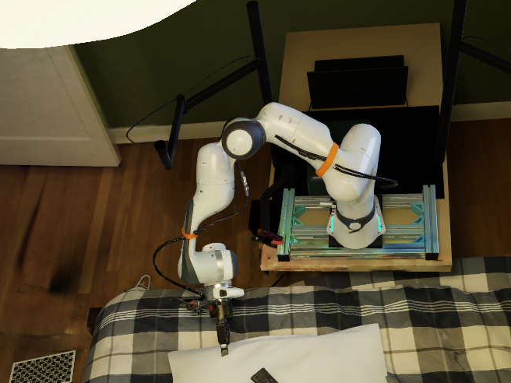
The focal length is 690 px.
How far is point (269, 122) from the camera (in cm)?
189.0
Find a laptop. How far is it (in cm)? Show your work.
Pixel: (372, 82)
Edges: (308, 84), (407, 79)
Size in pixels = √((407 − 308)² + (84 − 79)²) = 99 px
True size ≈ 33.9 cm
Distance = focal length × true size / size in pixels = 690 × 33.9 / 99 = 236.3 cm
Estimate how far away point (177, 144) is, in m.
3.65
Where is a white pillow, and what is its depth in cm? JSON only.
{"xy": [329, 367], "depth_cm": 204.6}
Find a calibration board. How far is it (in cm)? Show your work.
Pixel: (31, 377)
Edges: (9, 379), (73, 366)
Size in pixels = √((73 − 9)² + (379 − 366)²) = 65 px
True size ≈ 29.6 cm
Distance = focal length × true size / size in pixels = 690 × 29.6 / 65 = 314.2 cm
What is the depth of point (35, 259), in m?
3.41
